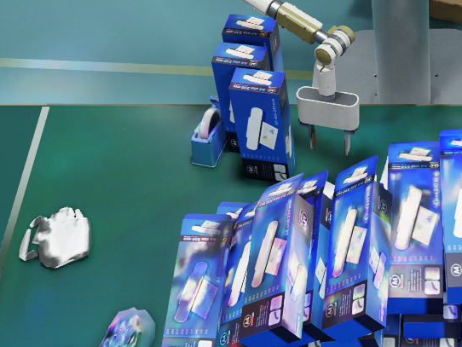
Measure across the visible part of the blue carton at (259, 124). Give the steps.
Actual span: about 14.3 cm
Endpoints: (236, 128), (291, 120)
Span in pixels = sqrt((291 - 236)^2 + (128 - 120)^2) = 56 px
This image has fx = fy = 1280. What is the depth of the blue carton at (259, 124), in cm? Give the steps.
Distance from the camera = focal length * actual span / span in pixels = 1280 * 14.3 / 56 = 326.9 cm
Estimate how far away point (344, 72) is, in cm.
401.6
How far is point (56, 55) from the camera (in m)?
4.793
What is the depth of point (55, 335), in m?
3.208
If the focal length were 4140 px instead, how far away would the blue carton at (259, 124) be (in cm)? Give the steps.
Distance from the camera = focal length * actual span / span in pixels = 4140 * 14.3 / 56 = 1057.2 cm
